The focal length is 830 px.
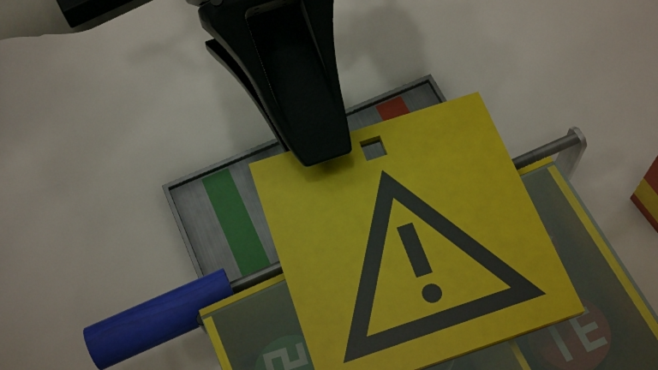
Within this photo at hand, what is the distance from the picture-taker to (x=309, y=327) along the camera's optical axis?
323 mm

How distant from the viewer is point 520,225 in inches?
13.24

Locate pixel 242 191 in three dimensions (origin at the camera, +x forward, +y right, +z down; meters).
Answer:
(0.451, -0.047, 0.004)

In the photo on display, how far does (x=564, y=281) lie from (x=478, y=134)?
7.2cm

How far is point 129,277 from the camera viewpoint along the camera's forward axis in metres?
0.440

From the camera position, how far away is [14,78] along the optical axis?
49.9cm

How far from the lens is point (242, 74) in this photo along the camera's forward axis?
37.5 centimetres

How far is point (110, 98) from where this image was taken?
48.9cm

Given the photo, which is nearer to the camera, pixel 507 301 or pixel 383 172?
pixel 507 301

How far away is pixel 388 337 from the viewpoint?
0.319 metres

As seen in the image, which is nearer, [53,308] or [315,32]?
[315,32]

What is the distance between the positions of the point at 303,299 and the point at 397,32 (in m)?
0.224

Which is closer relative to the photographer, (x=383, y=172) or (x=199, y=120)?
(x=383, y=172)

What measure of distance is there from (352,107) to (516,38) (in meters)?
0.110

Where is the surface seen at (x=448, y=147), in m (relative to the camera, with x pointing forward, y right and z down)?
(0.354, 0.051, -0.016)

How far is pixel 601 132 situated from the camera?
461mm

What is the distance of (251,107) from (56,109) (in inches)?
4.55
